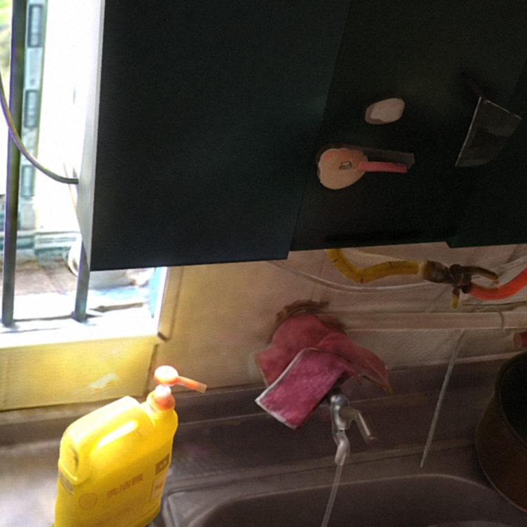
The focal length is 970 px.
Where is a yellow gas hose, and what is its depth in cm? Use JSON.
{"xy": [408, 270], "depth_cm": 117.7}
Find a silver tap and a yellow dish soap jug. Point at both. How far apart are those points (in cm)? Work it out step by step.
Silver tap: at (338, 400), depth ≈ 118.1 cm
Yellow dish soap jug: at (124, 442), depth ≈ 111.5 cm
Difference across the image ≈ 25.6 cm
Depth difference = 118.1 - 111.5 = 6.6 cm
Distance = sqrt(difference across the image^2 + depth difference^2) = sqrt(25.6^2 + 6.6^2) = 26.4 cm
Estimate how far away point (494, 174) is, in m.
0.931
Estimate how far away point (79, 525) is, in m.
1.136
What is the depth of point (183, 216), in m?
0.851
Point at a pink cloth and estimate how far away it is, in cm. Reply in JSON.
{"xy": [298, 379], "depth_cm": 119.3}
